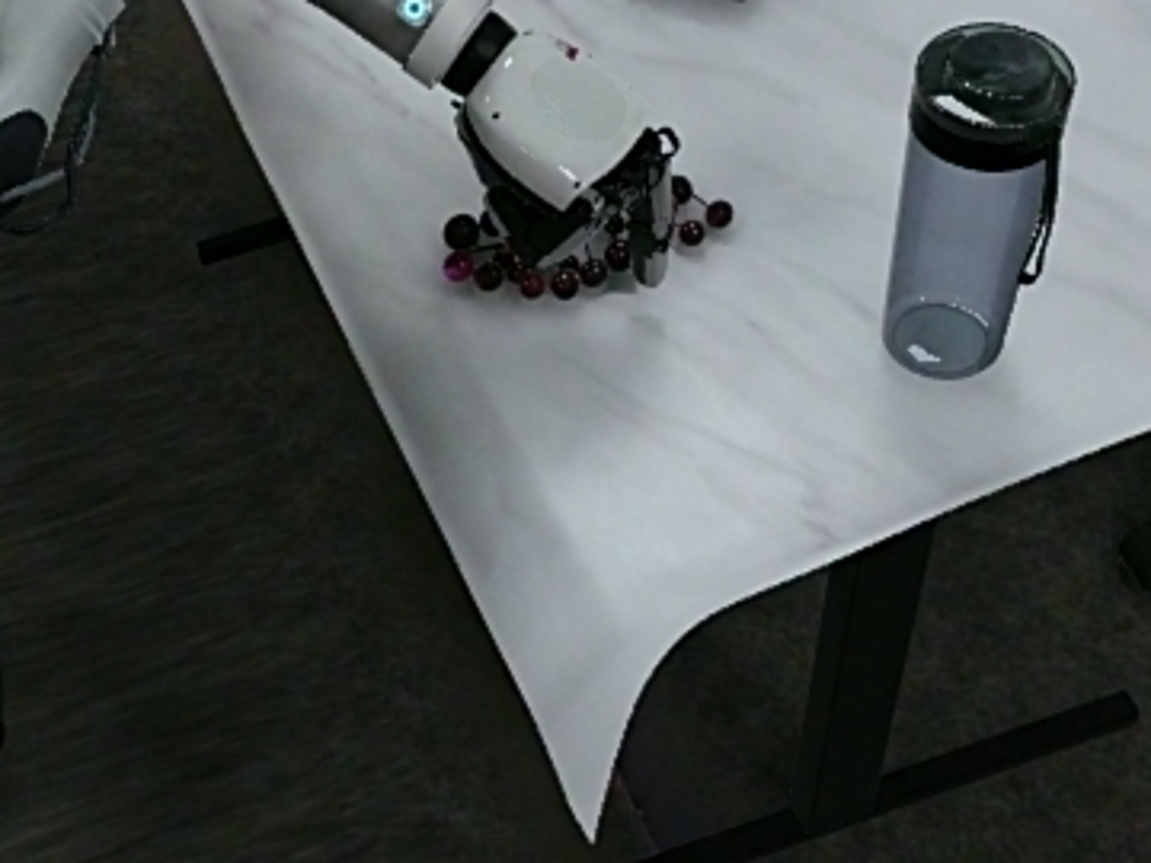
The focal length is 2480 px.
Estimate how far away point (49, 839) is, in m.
2.102
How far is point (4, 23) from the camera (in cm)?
134.1
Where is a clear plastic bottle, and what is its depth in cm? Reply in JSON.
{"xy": [941, 250], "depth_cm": 132.2}
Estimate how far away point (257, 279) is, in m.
2.494
